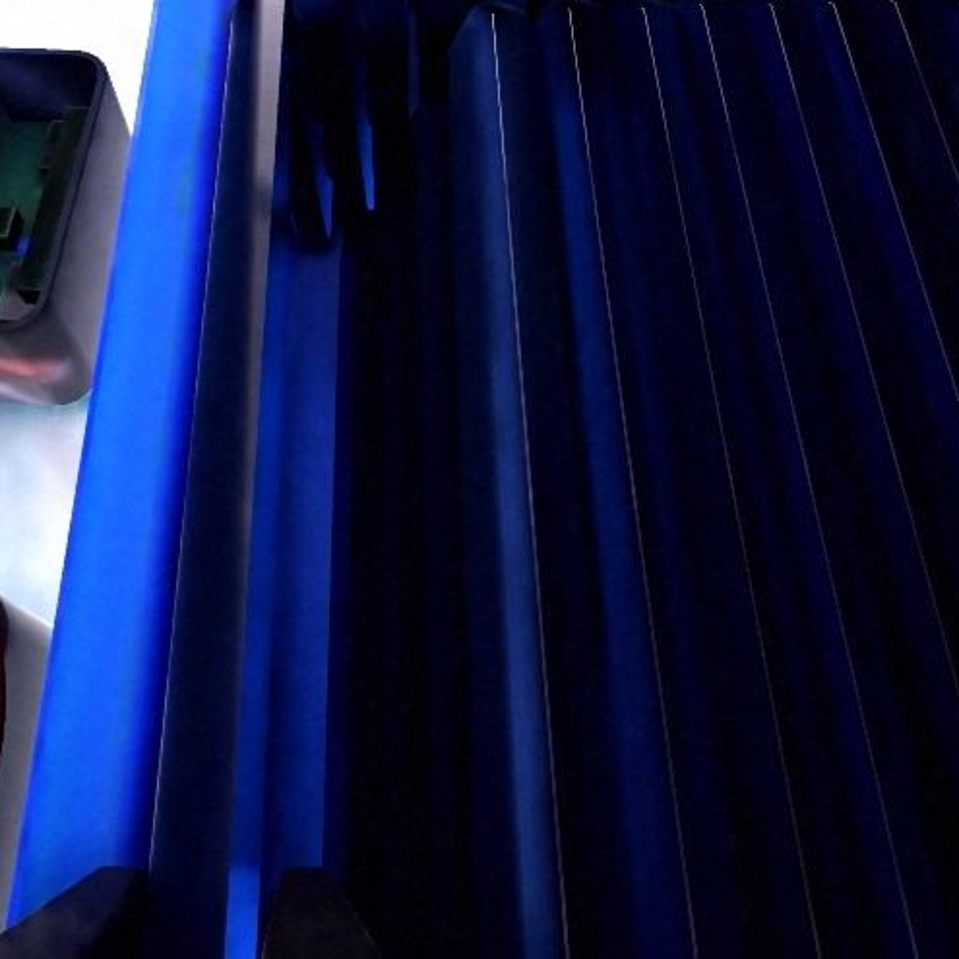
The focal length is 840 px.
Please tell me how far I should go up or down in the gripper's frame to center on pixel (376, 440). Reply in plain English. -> Go 3.8 centimetres up.
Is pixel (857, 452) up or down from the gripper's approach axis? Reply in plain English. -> Shift up.
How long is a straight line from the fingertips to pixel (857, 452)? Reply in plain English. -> About 7.8 centimetres from pixel (857, 452).
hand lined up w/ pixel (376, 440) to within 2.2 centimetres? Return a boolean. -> false
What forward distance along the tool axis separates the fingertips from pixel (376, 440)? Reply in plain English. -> 5.8 centimetres ahead.
